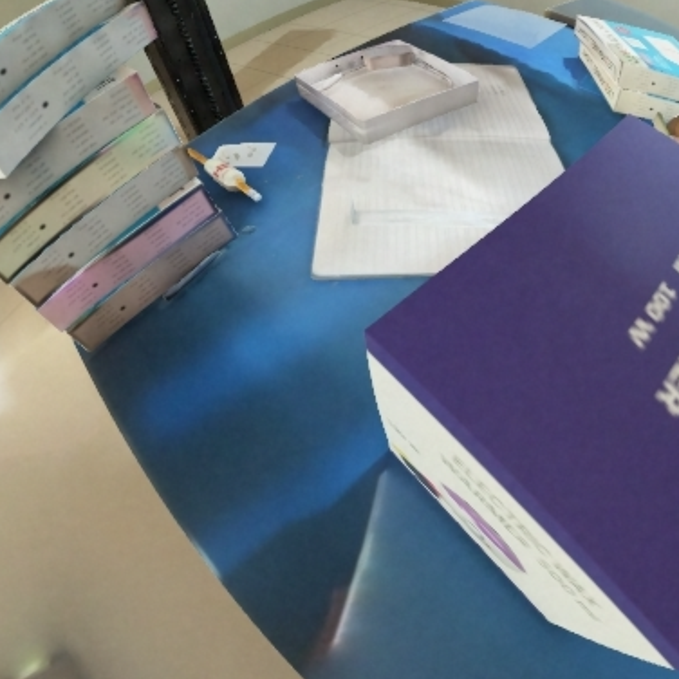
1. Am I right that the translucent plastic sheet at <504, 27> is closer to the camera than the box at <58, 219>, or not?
no
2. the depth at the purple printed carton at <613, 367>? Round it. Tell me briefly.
About 11 centimeters.
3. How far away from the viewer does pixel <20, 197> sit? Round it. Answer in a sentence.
It's about 22 centimeters away.
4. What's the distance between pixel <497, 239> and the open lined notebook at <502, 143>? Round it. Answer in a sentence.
It's about 33 centimeters.
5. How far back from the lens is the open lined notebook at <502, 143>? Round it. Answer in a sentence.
The camera is 40 centimeters from the open lined notebook at <502, 143>.
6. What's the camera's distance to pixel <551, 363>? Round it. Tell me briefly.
Looks like 12 centimeters.
